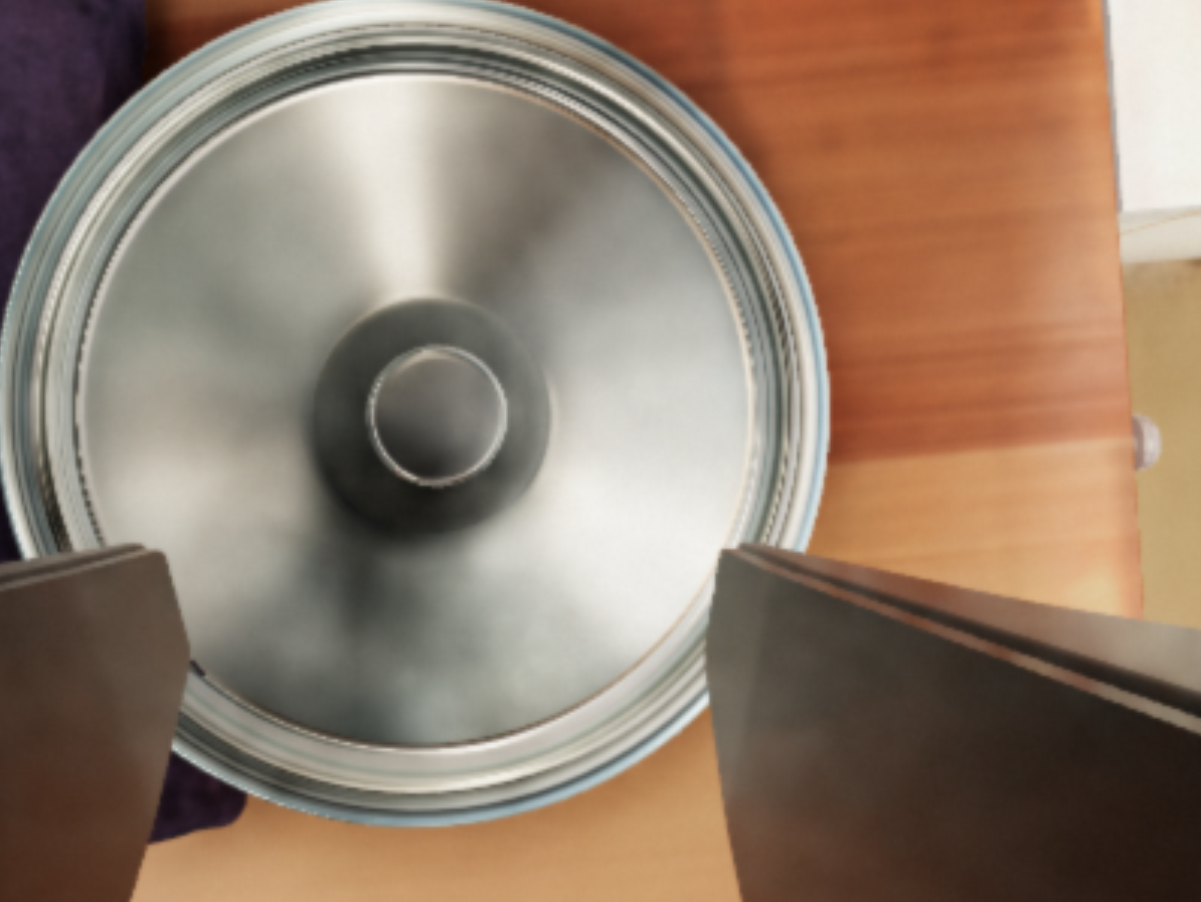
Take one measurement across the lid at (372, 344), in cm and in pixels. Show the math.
Physical size: about 9.4 cm
Opposite edges: (158, 75), (678, 731)
Apparent size = sqrt((678 - 158)^2 + (731 - 75)^2) = 837 px
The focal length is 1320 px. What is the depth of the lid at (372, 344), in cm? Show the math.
Distance from the camera = focal length * physical size / apparent size = 1320 * 9.4 / 837 = 14.8 cm
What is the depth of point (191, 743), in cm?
14.7
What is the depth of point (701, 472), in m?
0.156
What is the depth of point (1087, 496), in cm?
15.9
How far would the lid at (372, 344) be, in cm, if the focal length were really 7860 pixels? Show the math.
Distance from the camera = focal length * physical size / apparent size = 7860 * 9.4 / 837 = 88.3 cm
